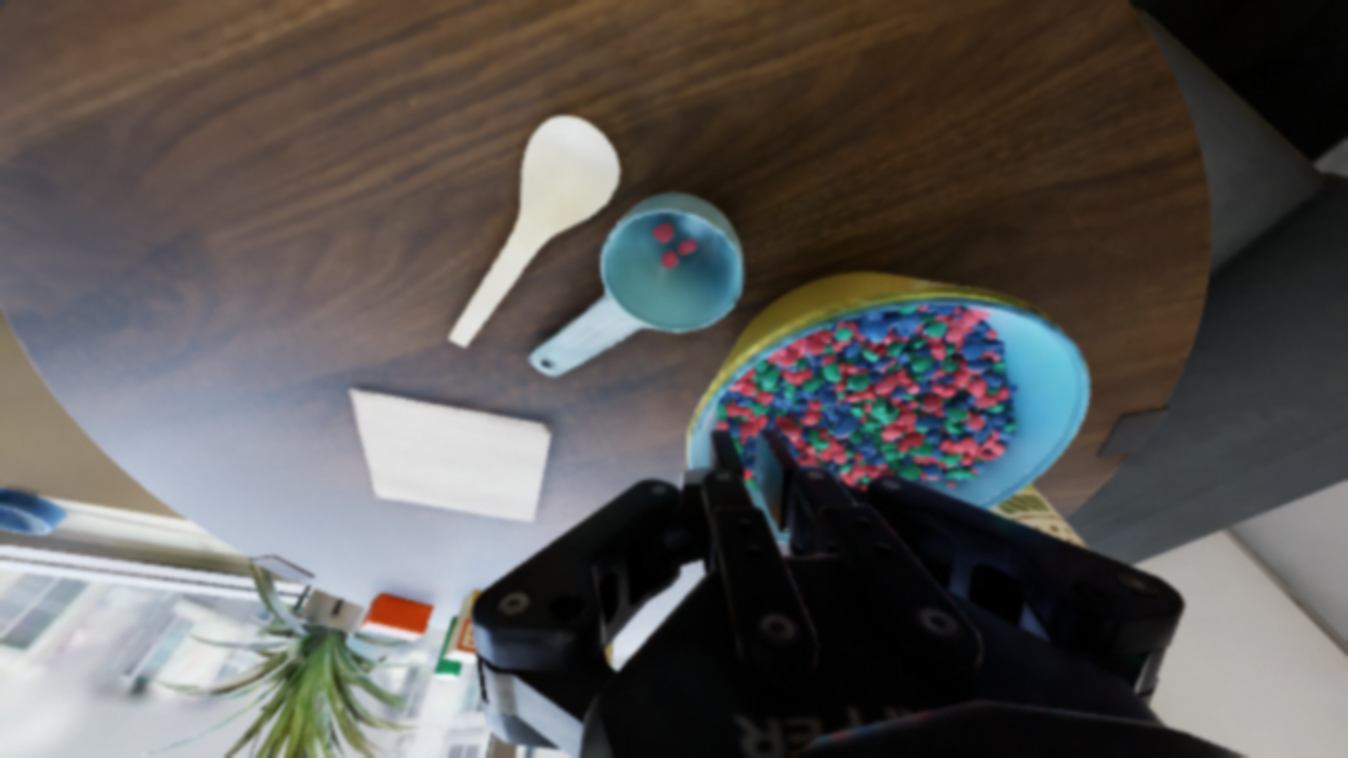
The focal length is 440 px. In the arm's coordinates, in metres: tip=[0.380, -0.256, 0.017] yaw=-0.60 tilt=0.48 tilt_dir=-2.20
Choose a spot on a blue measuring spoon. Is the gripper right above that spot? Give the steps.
Blue measuring spoon: pixel (719, 285)
Where the gripper would land: (730, 380)
Offset right in the image ≈ -0.004 m
Offset up in the image ≈ 0.027 m
Image right, in the arm's axes = (cos(yaw), sin(yaw)) = (cos(-0.60), sin(-0.60)) = (0.825, -0.565)
Image up, in the arm's axes = (-sin(yaw), cos(yaw)) = (0.565, 0.825)
Move = offset right · image right + offset up · image up = -0.004 · (0.825, -0.565) + 0.027 · (0.565, 0.825) = (0.012, 0.025) m
New position = tip + move = (0.380, -0.256) + (0.012, 0.025) = (0.392, -0.231) m
Distance to move = √(0.012² + 0.025²) = 0.028 m
Lined up (within 0.02 m)? 0.028 ≥ 0.02, so no
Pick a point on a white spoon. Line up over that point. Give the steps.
White spoon: pixel (569, 192)
Where the gripper would land: (730, 380)
Offset right in the image ≈ -0.071 m
Offset up in the image ≈ 0.064 m
Image right, in the arm's axes = (cos(yaw), sin(yaw)) = (cos(-0.60), sin(-0.60)) = (0.825, -0.565)
Image up, in the arm's axes = (-sin(yaw), cos(yaw)) = (0.565, 0.825)
Move = offset right · image right + offset up · image up = -0.071 · (0.825, -0.565) + 0.064 · (0.565, 0.825) = (-0.022, 0.093) m
New position = tip + move = (0.380, -0.256) + (-0.022, 0.093) = (0.358, -0.163) m
Distance to move = √((-0.022)² + 0.093²) = 0.096 m
Lined up to begin with (within 0.02 m)? 0.096 ≥ 0.02, so no
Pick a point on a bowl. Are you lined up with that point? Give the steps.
Bowl: pixel (1062, 394)
Where the gripper would land: (730, 380)
Offset right in the image ≈ 0.142 m
Offset up in the image ≈ 0.003 m
Image right, in the arm's axes = (cos(yaw), sin(yaw)) = (cos(-0.60), sin(-0.60)) = (0.825, -0.565)
Image up, in the arm's axes = (-sin(yaw), cos(yaw)) = (0.565, 0.825)
Move = offset right · image right + offset up · image up = 0.142 · (0.825, -0.565) + 0.003 · (0.565, 0.825) = (0.119, -0.078) m
New position = tip + move = (0.380, -0.256) + (0.119, -0.078) = (0.499, -0.334) m
Distance to move = √(0.119² + (-0.078)²) = 0.142 m
Lined up (within 0.02 m)? 0.142 ≥ 0.02, so no
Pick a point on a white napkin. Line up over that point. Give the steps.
White napkin: pixel (493, 474)
Where the gripper would land: (730, 380)
Offset right in the image ≈ -0.160 m
Offset up in the image ≈ -0.146 m
Image right, in the arm's axes = (cos(yaw), sin(yaw)) = (cos(-0.60), sin(-0.60)) = (0.825, -0.565)
Image up, in the arm's axes = (-sin(yaw), cos(yaw)) = (0.565, 0.825)
Move = offset right · image right + offset up · image up = -0.160 · (0.825, -0.565) + (-0.146) · (0.565, 0.825) = (-0.214, -0.030) m
New position = tip + move = (0.380, -0.256) + (-0.214, -0.030) = (0.166, -0.286) m
Distance to move = √((-0.214)² + (-0.030)²) = 0.216 m
Lined up to begin with (within 0.02 m)? 0.216 ≥ 0.02, so no
